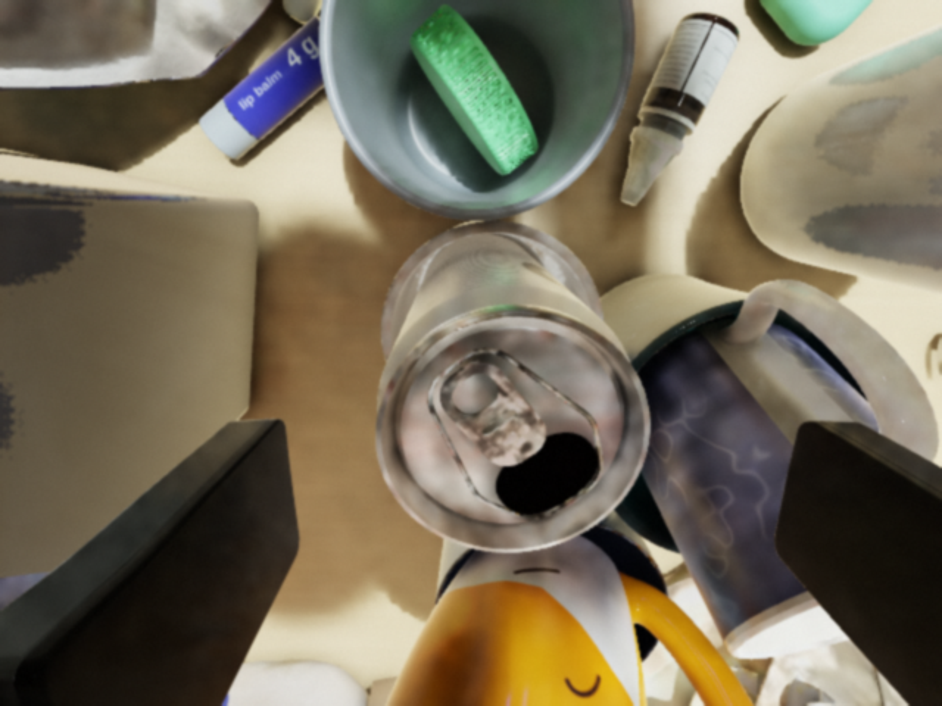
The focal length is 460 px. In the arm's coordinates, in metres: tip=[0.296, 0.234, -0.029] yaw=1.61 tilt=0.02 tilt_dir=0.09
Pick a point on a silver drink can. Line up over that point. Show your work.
Silver drink can: pixel (479, 347)
Where the gripper would land: (519, 405)
Error right in the picture ≈ -0.008 m
Error up in the picture ≈ 0.012 m
Picture right, in the arm's axes = (cos(yaw), sin(yaw)) = (cos(1.61), sin(1.61)) = (-0.039, 0.999)
Picture up, in the arm's axes = (-sin(yaw), cos(yaw)) = (-0.999, -0.039)
Move = error right * picture right + error up * picture up = -0.008 * (-0.039, 0.999) + 0.012 * (-0.999, -0.039) = (-0.012, -0.008) m
New position = tip + move = (0.296, 0.234) + (-0.012, -0.008) = (0.284, 0.226) m
Distance to move = sqrt((-0.012)^2 + (-0.008)^2) = 0.014 m
Lined up before the move (within 0.02 m)? 0.014 < 0.02, so yes
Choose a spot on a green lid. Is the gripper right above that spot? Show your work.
Green lid: pixel (489, 111)
Where the gripper would land: (519, 405)
Error right in the picture ≈ -0.002 m
Error up in the picture ≈ 0.067 m
Picture right, in the arm's axes = (cos(yaw), sin(yaw)) = (cos(1.61), sin(1.61)) = (-0.039, 0.999)
Picture up, in the arm's axes = (-sin(yaw), cos(yaw)) = (-0.999, -0.039)
Move = error right * picture right + error up * picture up = -0.002 * (-0.039, 0.999) + 0.067 * (-0.999, -0.039) = (-0.067, -0.005) m
New position = tip + move = (0.296, 0.234) + (-0.067, -0.005) = (0.229, 0.229) m
Distance to move = sqrt((-0.067)^2 + (-0.005)^2) = 0.067 m
Lined up (within 0.02 m)? 0.067 >= 0.02, so no
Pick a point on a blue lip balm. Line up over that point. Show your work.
Blue lip balm: pixel (234, 112)
Where the gripper would land: (519, 405)
Error right in the picture ≈ -0.108 m
Error up in the picture ≈ 0.074 m
Picture right, in the arm's axes = (cos(yaw), sin(yaw)) = (cos(1.61), sin(1.61)) = (-0.039, 0.999)
Picture up, in the arm's axes = (-sin(yaw), cos(yaw)) = (-0.999, -0.039)
Move = error right * picture right + error up * picture up = -0.108 * (-0.039, 0.999) + 0.074 * (-0.999, -0.039) = (-0.070, -0.111) m
New position = tip + move = (0.296, 0.234) + (-0.070, -0.111) = (0.226, 0.123) m
Distance to move = sqrt((-0.070)^2 + (-0.111)^2) = 0.131 m
Lined up before the move (within 0.02 m)? 0.131 >= 0.02, so no
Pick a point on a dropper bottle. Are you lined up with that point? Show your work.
Dropper bottle: pixel (680, 71)
Where the gripper would land: (519, 405)
Error right in the picture ≈ 0.076 m
Error up in the picture ≈ 0.088 m
Picture right, in the arm's axes = (cos(yaw), sin(yaw)) = (cos(1.61), sin(1.61)) = (-0.039, 0.999)
Picture up, in the arm's axes = (-sin(yaw), cos(yaw)) = (-0.999, -0.039)
Move = error right * picture right + error up * picture up = 0.076 * (-0.039, 0.999) + 0.088 * (-0.999, -0.039) = (-0.091, 0.072) m
New position = tip + move = (0.296, 0.234) + (-0.091, 0.072) = (0.205, 0.306) m
Distance to move = sqrt((-0.091)^2 + 0.072^2) = 0.116 m
Lined up (within 0.02 m)? 0.116 >= 0.02, so no
